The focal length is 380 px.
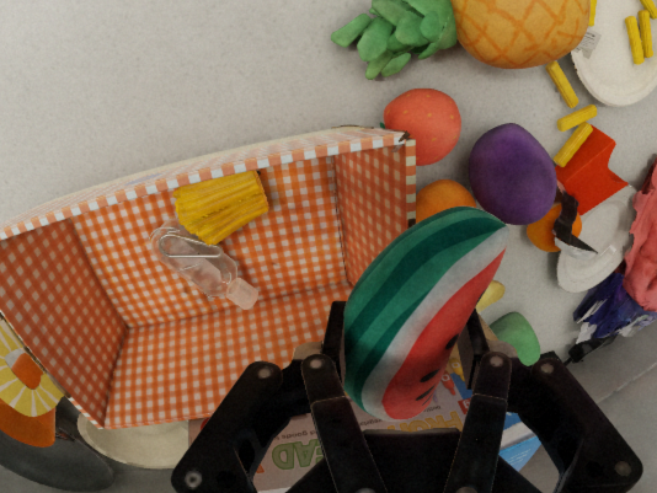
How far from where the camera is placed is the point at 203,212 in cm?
23.9

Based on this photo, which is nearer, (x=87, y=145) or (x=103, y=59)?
(x=103, y=59)

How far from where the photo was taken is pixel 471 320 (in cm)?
14.8

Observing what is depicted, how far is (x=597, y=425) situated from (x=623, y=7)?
36.8 centimetres

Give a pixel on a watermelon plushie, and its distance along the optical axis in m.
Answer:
(431, 266), 0.126 m

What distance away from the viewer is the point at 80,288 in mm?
254

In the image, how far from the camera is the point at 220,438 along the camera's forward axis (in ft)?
0.339

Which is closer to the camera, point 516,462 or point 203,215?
point 203,215

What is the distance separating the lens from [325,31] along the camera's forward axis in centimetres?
22.3

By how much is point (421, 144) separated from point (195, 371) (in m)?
0.240

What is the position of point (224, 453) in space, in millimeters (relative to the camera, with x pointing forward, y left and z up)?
(98, 33, -61)

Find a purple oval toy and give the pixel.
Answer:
[516, 156]

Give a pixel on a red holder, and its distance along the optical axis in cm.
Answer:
(593, 173), 29.1 cm

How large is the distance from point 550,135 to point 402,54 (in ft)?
0.575

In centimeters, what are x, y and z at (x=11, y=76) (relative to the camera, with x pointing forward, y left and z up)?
(18.7, 23.4, 11.5)

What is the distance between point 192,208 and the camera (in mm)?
235

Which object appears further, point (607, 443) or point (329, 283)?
point (329, 283)

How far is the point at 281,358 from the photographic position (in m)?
0.283

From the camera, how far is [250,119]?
24.8 cm

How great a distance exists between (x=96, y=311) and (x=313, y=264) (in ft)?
0.618
